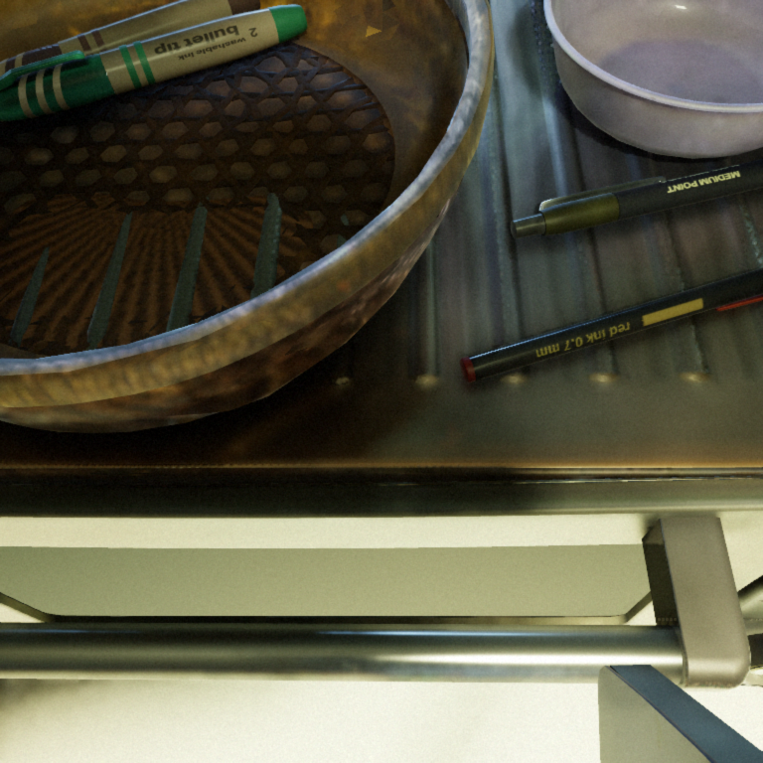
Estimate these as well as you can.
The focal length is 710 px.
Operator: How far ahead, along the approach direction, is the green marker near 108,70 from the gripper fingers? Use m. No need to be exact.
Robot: 0.17 m
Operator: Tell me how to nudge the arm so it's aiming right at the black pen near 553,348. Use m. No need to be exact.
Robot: 0.07 m right, then 0.07 m up
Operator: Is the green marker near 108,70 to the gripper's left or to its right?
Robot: Left
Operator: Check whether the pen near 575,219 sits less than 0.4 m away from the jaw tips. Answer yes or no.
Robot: Yes
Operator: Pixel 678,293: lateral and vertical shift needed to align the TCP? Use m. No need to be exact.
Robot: 0.11 m right, then 0.09 m up
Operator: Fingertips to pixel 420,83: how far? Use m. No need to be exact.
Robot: 0.25 m
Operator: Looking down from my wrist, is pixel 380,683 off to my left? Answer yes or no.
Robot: No
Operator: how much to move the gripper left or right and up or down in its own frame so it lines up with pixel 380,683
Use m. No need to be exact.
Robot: 0.01 m right, then 0.09 m down
